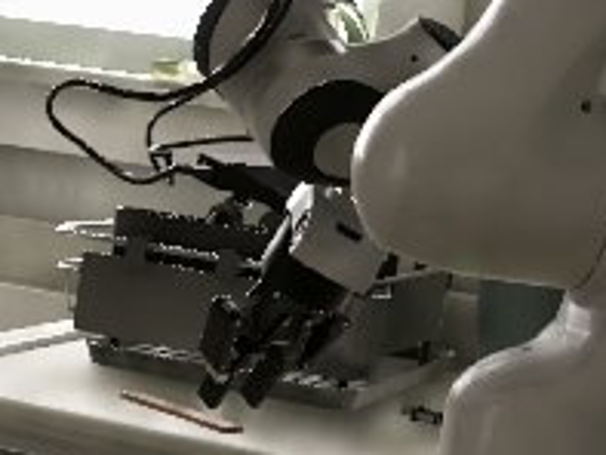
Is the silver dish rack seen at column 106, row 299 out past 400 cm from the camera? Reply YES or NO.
NO.
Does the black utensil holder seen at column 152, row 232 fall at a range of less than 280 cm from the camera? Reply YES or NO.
YES.
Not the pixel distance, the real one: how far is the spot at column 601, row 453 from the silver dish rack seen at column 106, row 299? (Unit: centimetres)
79.2
